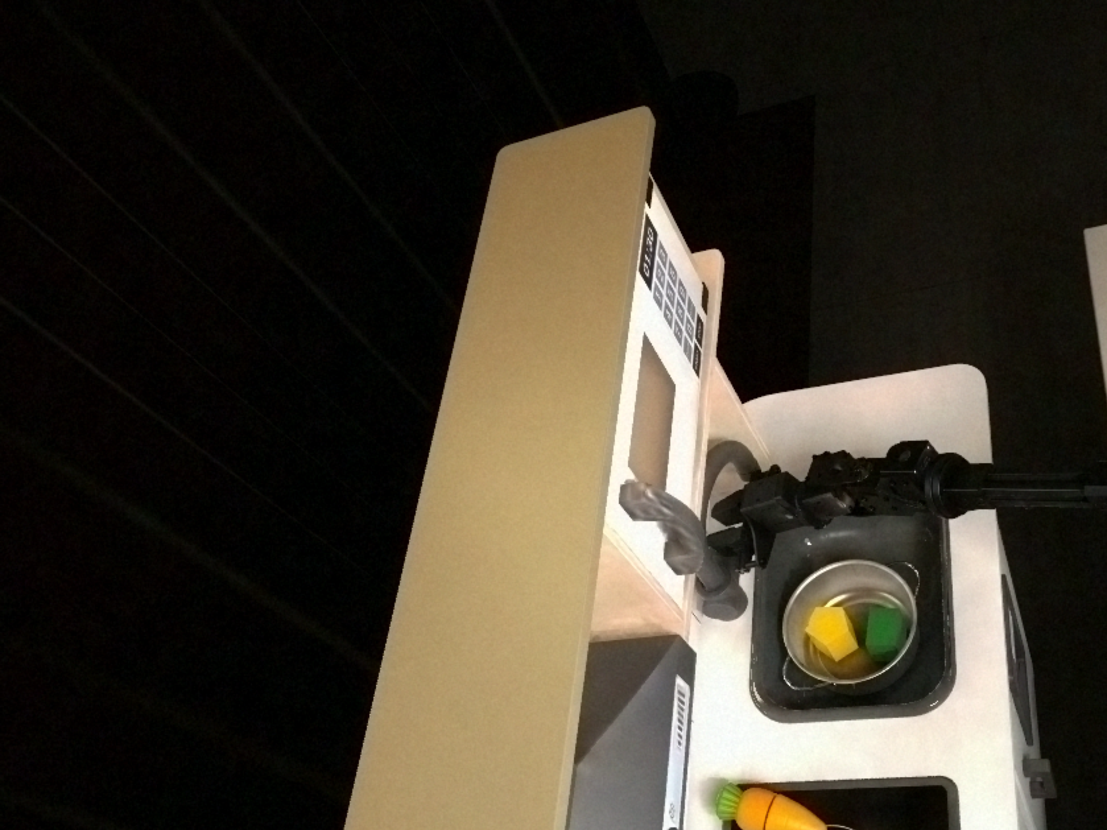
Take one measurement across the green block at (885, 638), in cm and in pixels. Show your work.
Physical size ≈ 5.0 cm
Edges: (883, 660), (889, 608)
Size in pixels = √((889 - 883)² + (660 - 608)²) = 52 px
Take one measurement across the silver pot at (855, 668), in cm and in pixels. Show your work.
Physical size ≈ 12.4 cm
Edges: (782, 625), (919, 628)
Size in pixels = √((919 - 782)² + (628 - 625)²) = 137 px
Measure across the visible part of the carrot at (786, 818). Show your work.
Physical size ≈ 4.8 cm
Edges: (766, 815), (825, 825)
Size in pixels = √((825 - 766)² + (825 - 815)²) = 60 px
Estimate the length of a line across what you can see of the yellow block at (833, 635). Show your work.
Physical size ≈ 5.4 cm
Edges: (816, 607), (846, 655)
Size in pixels = √((846 - 816)² + (655 - 607)²) = 57 px
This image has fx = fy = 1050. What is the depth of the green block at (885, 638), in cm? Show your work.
Depth = focal length · physical size / size in pixels = 1050 · 5.0 / 52 = 101.0 cm
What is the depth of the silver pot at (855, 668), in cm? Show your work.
Depth = focal length · physical size / size in pixels = 1050 · 12.4 / 137 = 95.0 cm
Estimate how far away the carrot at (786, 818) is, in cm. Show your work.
Depth = focal length · physical size / size in pixels = 1050 · 4.8 / 60 = 84.0 cm
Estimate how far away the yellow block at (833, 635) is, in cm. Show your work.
Depth = focal length · physical size / size in pixels = 1050 · 5.4 / 57 = 99.5 cm
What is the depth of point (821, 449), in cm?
103.0
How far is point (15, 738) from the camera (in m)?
1.140
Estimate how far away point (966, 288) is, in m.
1.762
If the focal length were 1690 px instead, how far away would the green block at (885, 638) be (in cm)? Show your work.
Depth = focal length · physical size / size in pixels = 1690 · 5.0 / 52 = 162.5 cm
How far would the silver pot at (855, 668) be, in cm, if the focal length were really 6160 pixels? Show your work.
Depth = focal length · physical size / size in pixels = 6160 · 12.4 / 137 = 557.5 cm
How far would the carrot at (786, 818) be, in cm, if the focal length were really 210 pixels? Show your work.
Depth = focal length · physical size / size in pixels = 210 · 4.8 / 60 = 16.8 cm
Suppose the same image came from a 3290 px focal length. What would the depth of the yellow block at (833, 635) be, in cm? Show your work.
Depth = focal length · physical size / size in pixels = 3290 · 5.4 / 57 = 311.7 cm
